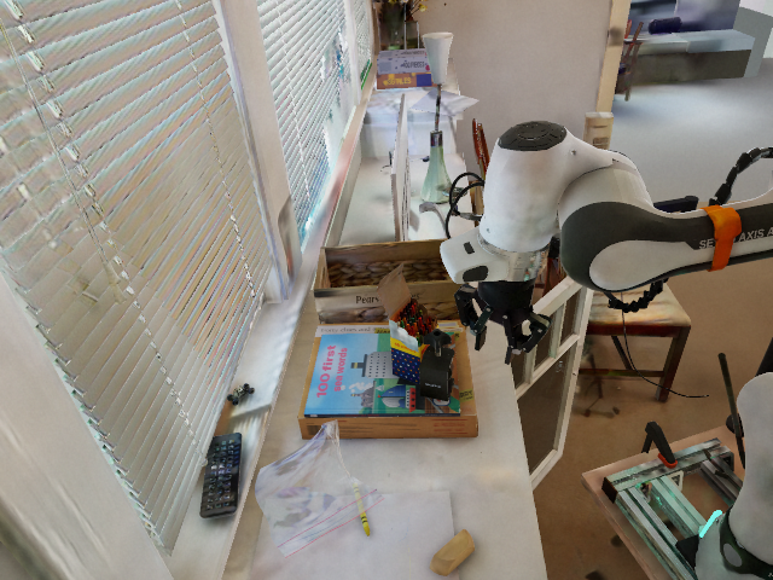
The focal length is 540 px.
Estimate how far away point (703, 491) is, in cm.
109.4
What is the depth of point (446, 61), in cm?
181.4
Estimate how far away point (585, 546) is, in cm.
183.4
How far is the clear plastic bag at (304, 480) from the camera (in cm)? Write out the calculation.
Real span: about 13.1 cm
Edges: (288, 454), (334, 529)
Span in the image = sqrt((334 - 288)^2 + (529 - 454)^2) = 88 px
Distance = focal length * real span / span in the image = 540 * 13.1 / 88 = 80.4 cm
